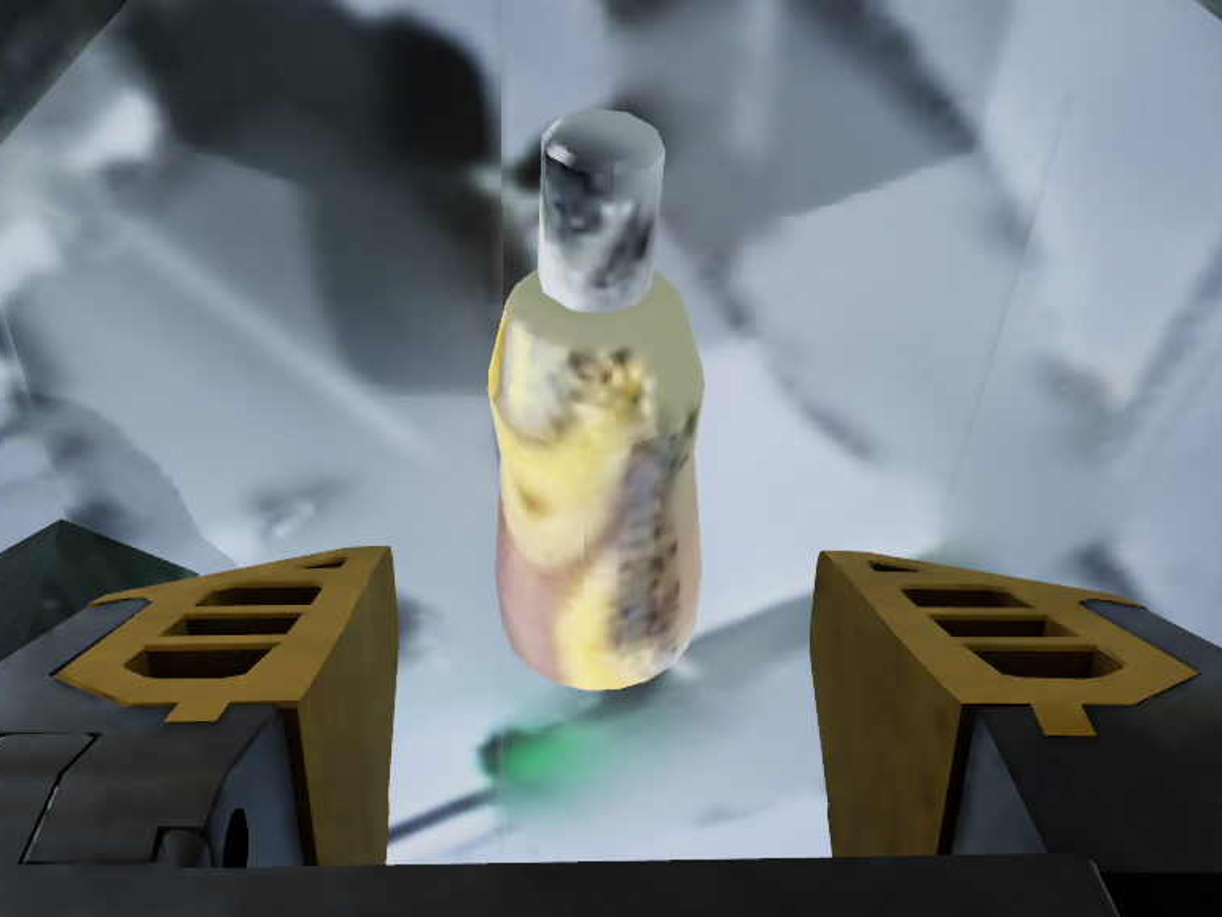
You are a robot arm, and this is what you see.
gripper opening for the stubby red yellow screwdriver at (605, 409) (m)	0.03
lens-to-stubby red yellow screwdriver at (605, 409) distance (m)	0.16
